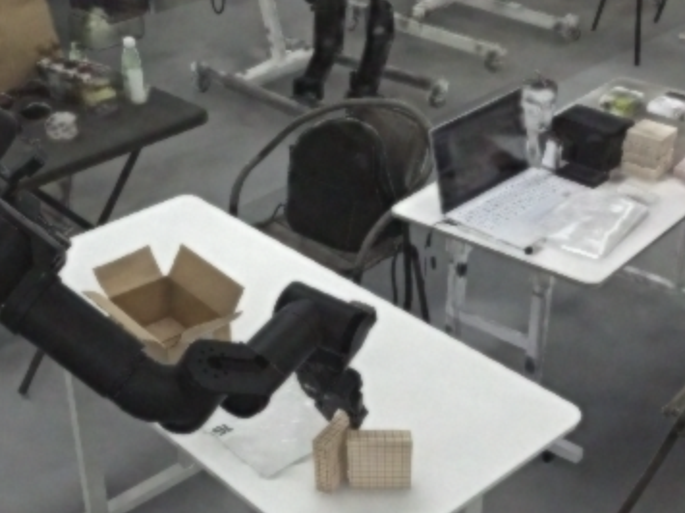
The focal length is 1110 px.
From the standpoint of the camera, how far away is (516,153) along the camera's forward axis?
3.033 m

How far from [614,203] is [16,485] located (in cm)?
175.9

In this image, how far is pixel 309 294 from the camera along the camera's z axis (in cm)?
157.1

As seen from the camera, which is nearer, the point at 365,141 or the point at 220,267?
the point at 220,267

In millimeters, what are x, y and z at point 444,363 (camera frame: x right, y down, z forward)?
(197, 206, 2135)

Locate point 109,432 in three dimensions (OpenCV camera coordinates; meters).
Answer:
(-0.678, 0.512, 3.166)

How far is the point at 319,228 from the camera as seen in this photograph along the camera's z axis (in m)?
3.227

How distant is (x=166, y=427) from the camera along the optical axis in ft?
4.607

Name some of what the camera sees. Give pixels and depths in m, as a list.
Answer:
- laptop (500, 180): 3.000 m
- bigger plaid box (384, 456): 1.784 m
- backpack (319, 164): 3.208 m

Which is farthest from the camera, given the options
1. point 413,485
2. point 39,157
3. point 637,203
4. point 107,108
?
point 107,108

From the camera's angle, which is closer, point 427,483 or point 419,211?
point 427,483

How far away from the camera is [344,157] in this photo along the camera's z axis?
3156 millimetres

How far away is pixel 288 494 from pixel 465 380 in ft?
1.491

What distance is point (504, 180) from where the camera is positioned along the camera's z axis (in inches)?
118.60

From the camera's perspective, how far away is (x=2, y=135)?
4.839ft

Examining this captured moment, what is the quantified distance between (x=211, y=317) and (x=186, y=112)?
1.344m

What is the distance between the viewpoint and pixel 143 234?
256.9cm

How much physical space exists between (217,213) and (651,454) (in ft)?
4.621
